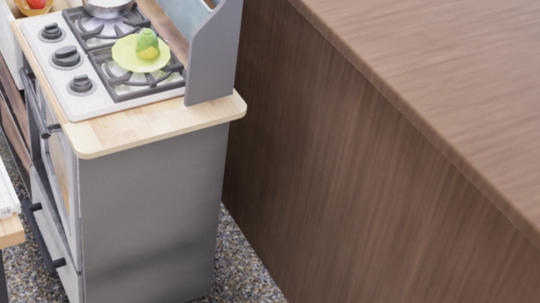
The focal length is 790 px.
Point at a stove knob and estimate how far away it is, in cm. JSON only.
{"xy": [67, 53], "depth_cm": 131.5}
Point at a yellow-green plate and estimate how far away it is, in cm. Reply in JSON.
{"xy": [134, 64], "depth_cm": 130.0}
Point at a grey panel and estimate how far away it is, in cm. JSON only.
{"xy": [74, 287], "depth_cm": 148.3}
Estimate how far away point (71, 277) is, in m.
1.482
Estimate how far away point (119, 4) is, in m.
1.444
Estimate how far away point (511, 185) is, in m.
0.973
